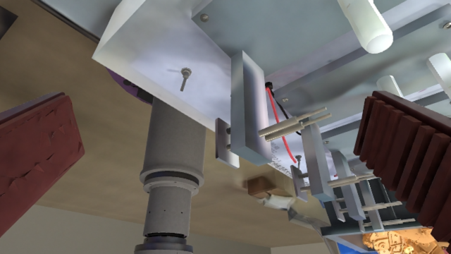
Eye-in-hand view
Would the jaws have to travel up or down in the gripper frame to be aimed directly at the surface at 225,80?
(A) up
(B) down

B

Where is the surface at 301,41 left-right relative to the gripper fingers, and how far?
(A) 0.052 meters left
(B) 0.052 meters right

B

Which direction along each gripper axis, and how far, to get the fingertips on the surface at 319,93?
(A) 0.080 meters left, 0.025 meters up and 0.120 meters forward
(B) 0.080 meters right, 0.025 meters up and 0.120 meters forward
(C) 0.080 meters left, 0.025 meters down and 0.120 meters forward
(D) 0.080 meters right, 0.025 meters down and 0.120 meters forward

D

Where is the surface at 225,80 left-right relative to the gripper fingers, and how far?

0.003 meters right

